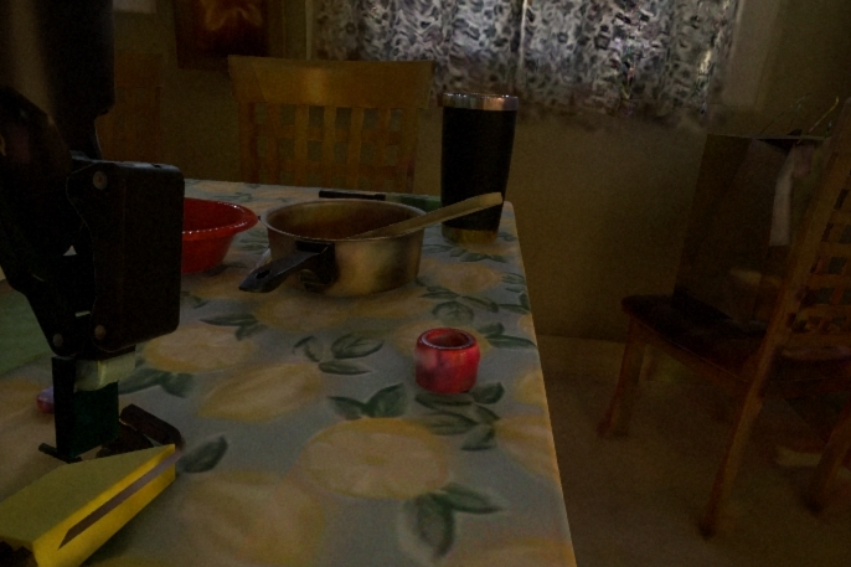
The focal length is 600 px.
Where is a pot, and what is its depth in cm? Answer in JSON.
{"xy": [324, 254], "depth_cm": 51.6}
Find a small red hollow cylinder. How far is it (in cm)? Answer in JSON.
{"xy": [447, 367], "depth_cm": 38.6}
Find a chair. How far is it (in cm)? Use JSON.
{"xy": [850, 360], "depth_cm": 128.1}
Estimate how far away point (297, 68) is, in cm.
119.3
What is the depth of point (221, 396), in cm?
37.9
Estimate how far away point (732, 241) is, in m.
1.281
